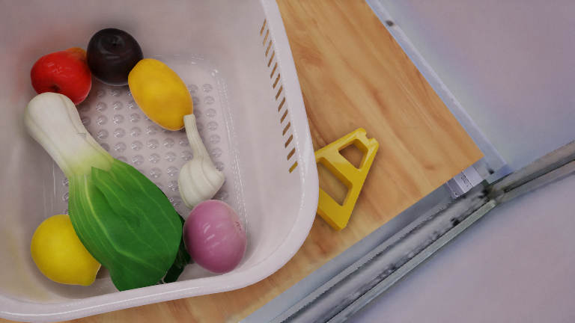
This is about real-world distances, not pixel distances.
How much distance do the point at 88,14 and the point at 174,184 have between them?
21.1 cm

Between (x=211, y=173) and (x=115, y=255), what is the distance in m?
0.135

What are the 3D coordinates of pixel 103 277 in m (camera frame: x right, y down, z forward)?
(-0.188, 0.118, 0.442)

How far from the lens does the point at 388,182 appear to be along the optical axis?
562 millimetres

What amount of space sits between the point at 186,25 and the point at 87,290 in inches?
12.54

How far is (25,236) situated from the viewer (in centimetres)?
41.9

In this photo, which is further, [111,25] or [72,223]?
[111,25]

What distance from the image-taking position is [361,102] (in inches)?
23.70

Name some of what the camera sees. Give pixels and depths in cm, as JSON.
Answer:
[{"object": "purple onion", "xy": [222, 240], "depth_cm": 41.3}, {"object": "leafy green bok choy", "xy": [138, 240], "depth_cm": 37.8}, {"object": "yellow mango", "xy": [149, 88], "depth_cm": 47.0}, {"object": "dark round fruit", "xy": [118, 45], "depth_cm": 48.3}, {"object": "white garlic bulb", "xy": [192, 185], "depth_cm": 46.2}]

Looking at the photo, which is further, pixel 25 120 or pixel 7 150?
pixel 25 120

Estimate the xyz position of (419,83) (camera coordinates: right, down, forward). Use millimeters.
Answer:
(195, -115, 639)

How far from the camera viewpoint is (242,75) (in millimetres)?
511

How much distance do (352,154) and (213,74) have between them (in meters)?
0.208

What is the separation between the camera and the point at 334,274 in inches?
21.48

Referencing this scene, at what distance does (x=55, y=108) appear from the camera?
43.8 centimetres

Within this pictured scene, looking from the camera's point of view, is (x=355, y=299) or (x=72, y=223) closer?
(x=72, y=223)

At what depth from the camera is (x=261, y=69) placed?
459 mm

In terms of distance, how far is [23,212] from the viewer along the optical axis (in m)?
0.424
